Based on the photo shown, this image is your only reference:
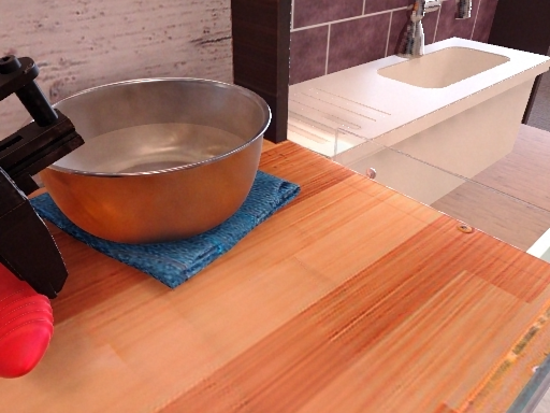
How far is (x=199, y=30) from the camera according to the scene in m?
0.30

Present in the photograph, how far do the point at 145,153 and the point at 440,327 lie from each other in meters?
0.19

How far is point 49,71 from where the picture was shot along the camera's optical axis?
25.1 cm

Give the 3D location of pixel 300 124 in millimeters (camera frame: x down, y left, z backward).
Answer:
(-63, -19, -359)

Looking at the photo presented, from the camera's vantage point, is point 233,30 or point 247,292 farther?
point 233,30

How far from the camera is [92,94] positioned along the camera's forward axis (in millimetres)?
264

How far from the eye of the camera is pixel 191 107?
0.28 metres

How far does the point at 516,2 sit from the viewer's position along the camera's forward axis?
0.63 meters

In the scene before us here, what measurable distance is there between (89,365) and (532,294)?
0.606ft

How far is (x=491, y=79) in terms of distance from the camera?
45.9cm

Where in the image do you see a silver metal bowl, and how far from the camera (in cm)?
[184,136], 29.1 cm

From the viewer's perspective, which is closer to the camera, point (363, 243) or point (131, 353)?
point (131, 353)

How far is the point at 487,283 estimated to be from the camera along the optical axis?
0.694ft

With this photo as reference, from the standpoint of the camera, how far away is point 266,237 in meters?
0.24

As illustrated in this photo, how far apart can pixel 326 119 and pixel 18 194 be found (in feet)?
0.88

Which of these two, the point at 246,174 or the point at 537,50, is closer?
the point at 246,174

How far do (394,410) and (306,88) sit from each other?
32.2 cm

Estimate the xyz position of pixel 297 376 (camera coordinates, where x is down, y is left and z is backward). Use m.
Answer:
(0.061, -0.008, -0.168)
